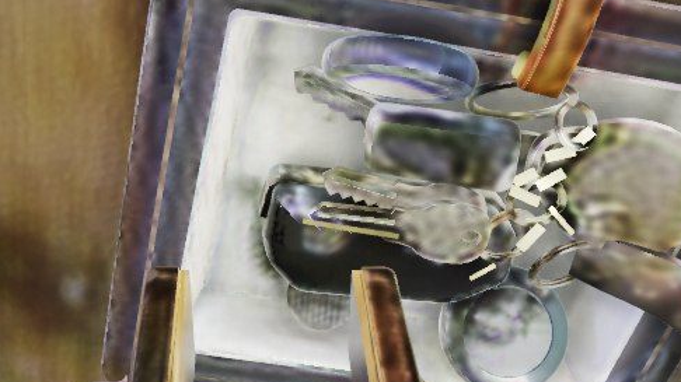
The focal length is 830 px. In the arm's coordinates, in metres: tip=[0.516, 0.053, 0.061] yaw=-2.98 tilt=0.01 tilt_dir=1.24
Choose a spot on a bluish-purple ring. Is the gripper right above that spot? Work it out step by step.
Bluish-purple ring: pixel (356, 59)
Where the gripper would land: (265, 114)
Offset right in the picture ≈ 0.020 m
Offset up in the picture ≈ 0.029 m
Picture right, in the arm's axes = (cos(yaw), sin(yaw)) = (cos(-2.98), sin(-2.98)) = (-0.987, -0.161)
Picture up, in the arm's axes = (-sin(yaw), cos(yaw)) = (0.161, -0.987)
Move = offset right × picture right + offset up × picture up = 0.020 × (-0.987, -0.161) + 0.029 × (0.161, -0.987) = (-0.015, -0.032) m
Target = tip + move = (0.516, 0.053) + (-0.015, -0.032) = (0.501, 0.021) m
Distance to move = √((-0.015)² + (-0.032)²) = 0.035 m
Lined up (within 0.02 m)? 0.035 ≥ 0.02, so no
